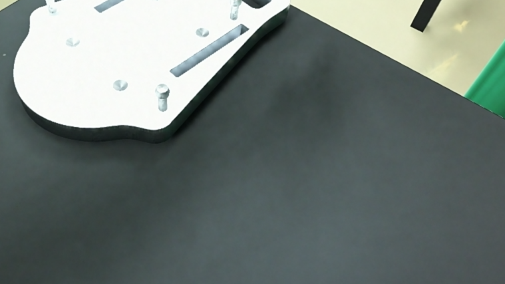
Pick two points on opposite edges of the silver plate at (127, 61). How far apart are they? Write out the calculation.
Actual size ≈ 26.8 cm
Edges: (15, 85), (284, 20)
Size in the image = sqrt((284 - 15)^2 + (85 - 20)^2) = 277 px
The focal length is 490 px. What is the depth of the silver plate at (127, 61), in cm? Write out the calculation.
Distance = focal length * actual size / size in the image = 490 * 26.8 / 277 = 47.4 cm
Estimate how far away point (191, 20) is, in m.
0.475
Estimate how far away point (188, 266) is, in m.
0.351
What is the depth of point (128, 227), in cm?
36.6
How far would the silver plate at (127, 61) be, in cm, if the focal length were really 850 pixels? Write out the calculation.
Distance = focal length * actual size / size in the image = 850 * 26.8 / 277 = 82.2 cm
